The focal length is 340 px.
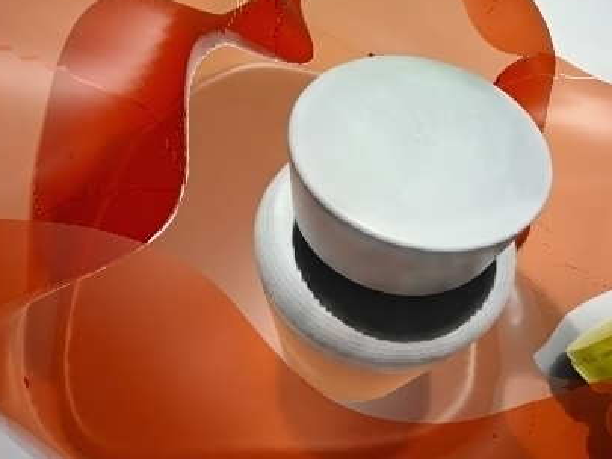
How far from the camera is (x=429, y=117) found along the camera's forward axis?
5.0cm

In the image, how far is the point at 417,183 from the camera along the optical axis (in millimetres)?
43

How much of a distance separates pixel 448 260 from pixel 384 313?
1.8 cm

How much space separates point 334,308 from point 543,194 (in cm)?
3.5

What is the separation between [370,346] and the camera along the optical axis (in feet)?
0.177

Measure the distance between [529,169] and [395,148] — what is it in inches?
0.76

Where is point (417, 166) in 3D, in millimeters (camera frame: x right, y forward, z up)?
(16, 45, 8)

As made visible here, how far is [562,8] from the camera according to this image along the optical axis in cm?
27.3

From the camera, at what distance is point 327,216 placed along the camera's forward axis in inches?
1.71

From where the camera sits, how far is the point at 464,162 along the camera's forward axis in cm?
4.5

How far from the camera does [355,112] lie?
0.051 metres

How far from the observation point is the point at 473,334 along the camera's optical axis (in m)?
0.055

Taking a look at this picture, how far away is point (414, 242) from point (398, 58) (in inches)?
1.45

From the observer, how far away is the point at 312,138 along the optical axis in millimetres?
48

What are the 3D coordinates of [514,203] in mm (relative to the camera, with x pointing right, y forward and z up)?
(29, 41, 3)

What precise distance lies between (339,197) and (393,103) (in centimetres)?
2.0

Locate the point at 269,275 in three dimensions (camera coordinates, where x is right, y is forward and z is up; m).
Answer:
(-0.005, 0.062, -0.009)
